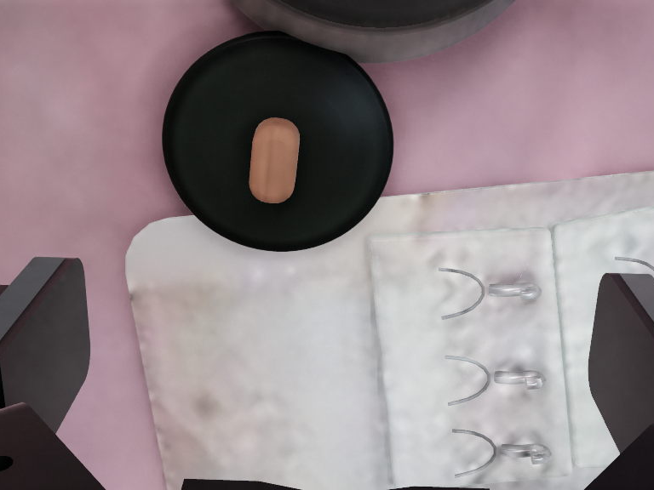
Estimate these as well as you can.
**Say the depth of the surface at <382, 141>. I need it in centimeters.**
~22.9 centimeters

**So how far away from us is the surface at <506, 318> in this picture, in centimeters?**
~25.1 centimeters

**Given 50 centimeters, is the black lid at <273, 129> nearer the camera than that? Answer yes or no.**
Yes

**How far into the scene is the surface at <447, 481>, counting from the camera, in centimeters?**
~26.0 centimeters

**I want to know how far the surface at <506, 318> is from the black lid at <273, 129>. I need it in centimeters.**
~8.6 centimeters

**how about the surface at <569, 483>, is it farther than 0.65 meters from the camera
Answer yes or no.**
No

